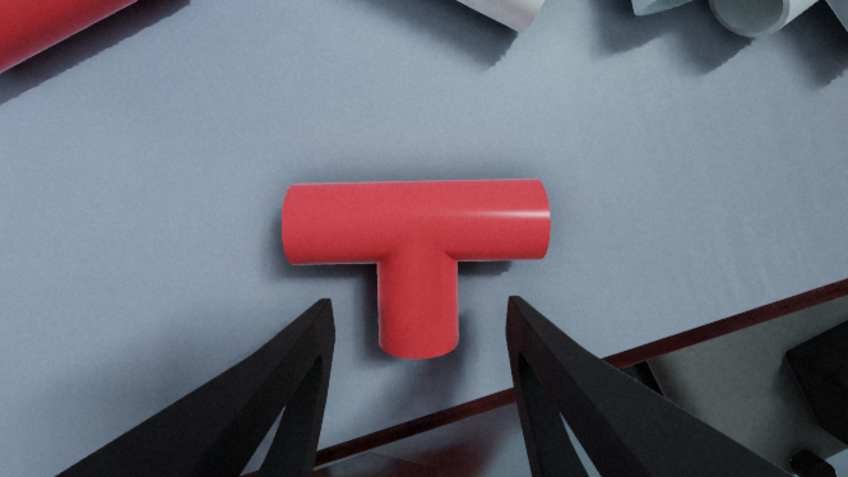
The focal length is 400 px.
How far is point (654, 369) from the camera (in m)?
0.605
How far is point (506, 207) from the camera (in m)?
0.109
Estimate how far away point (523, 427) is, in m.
0.098
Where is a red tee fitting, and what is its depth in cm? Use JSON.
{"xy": [413, 265], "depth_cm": 10.9}
